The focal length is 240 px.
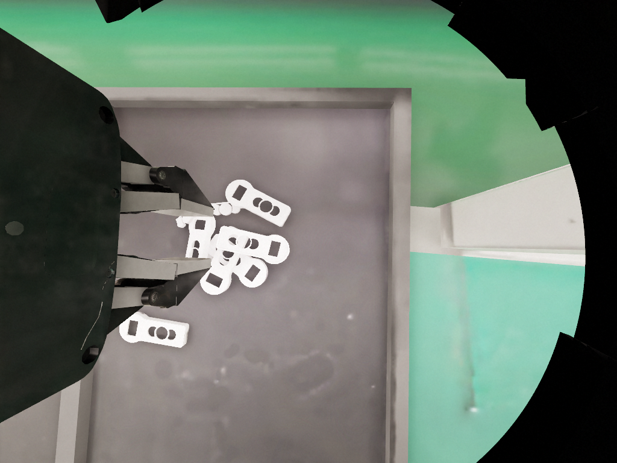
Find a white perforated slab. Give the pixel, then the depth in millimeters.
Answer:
[210,289], 194 millimeters

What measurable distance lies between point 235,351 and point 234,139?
18.7 cm

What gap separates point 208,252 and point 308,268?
87 millimetres

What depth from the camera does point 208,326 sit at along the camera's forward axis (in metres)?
0.20

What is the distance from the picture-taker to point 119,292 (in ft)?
0.31

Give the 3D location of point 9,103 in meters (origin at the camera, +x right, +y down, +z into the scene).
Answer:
(-0.061, -0.026, 0.048)

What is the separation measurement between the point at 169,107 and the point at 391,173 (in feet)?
0.69

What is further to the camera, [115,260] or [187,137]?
[187,137]

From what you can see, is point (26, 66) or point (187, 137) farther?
point (187, 137)

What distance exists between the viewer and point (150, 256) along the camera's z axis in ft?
0.69

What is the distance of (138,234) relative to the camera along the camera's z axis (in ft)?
0.70

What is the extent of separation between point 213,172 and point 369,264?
16.1 centimetres

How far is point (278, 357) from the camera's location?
0.20m

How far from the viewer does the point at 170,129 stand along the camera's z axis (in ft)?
0.71

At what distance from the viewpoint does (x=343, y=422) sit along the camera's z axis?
0.641 ft

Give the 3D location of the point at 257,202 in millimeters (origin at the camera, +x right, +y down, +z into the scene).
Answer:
(-45, -25, 209)

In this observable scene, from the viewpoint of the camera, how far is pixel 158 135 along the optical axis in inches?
8.53

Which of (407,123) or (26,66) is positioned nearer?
(26,66)
